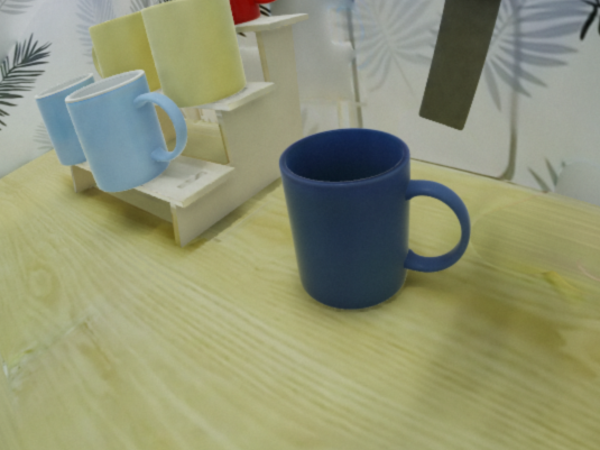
Work out how far the pale yellow mug seen at (x=205, y=46) is from the camera's viewpoint. Roughly is fine. Spell it out. -> thirty centimetres
Work out how far point (x=178, y=225) is from the camera's viewpoint. Roughly is fine. Spell it out. -> thirty-four centimetres
Work out how far the light blue mug seen at (x=127, y=120) is from the camera's viewpoint. Roughly is fine. Spell it out. -> thirty-two centimetres
Work out how far the wooden tiered shelf seen at (x=264, y=111) is from the camera's viewpoint. Roughly is fine. Spell it out. -> thirty-nine centimetres
Work out how far the navy blue mug seen at (x=323, y=175) is from the camera's viewpoint. Roughly is fine. Spell it out. -> twenty-eight centimetres
Work out how far point (x=351, y=247) is from the camera's viewpoint. Roughly is fine. Spell it out. -> twenty-three centimetres
